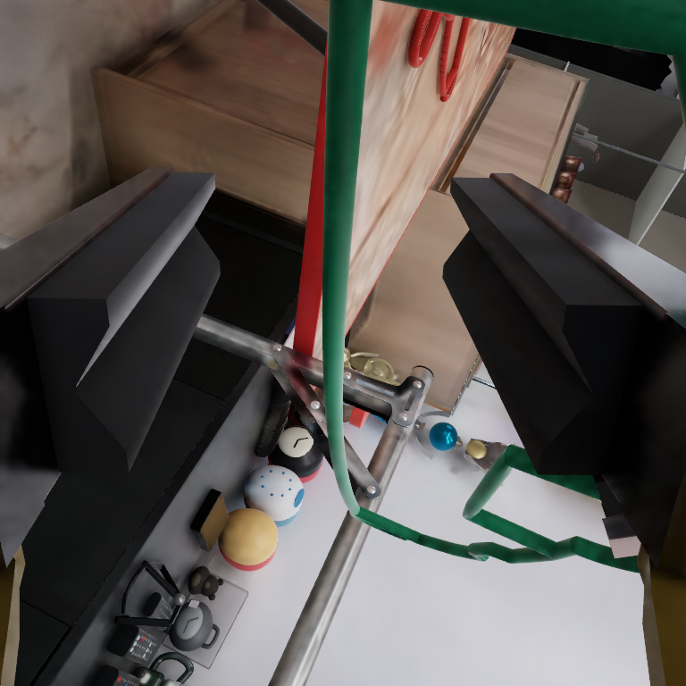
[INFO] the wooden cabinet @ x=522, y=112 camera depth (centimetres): 138.3
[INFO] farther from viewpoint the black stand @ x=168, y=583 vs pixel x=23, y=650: black stand @ x=168, y=583
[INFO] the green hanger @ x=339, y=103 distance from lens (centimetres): 9.1
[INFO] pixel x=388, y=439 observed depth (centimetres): 56.4
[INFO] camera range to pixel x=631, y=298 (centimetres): 6.7
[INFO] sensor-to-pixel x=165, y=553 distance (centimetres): 101.9
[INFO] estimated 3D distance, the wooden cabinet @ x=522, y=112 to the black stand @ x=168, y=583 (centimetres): 111.6
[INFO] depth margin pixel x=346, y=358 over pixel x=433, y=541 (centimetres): 112.5
